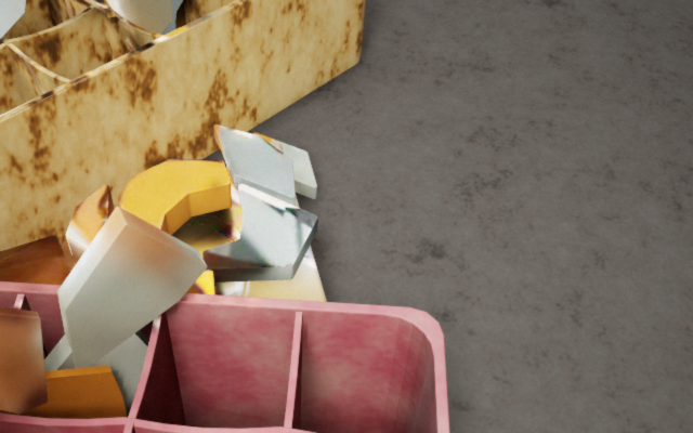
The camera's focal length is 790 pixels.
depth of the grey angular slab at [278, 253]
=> approximately 475 mm
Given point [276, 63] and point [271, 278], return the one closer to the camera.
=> point [271, 278]
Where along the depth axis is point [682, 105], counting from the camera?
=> approximately 709 mm
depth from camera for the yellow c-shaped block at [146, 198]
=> approximately 489 mm
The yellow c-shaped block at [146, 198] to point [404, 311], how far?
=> approximately 198 mm
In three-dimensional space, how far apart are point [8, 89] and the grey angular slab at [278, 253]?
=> approximately 227 mm
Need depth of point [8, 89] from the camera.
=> approximately 536 mm
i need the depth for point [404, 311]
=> approximately 375 mm
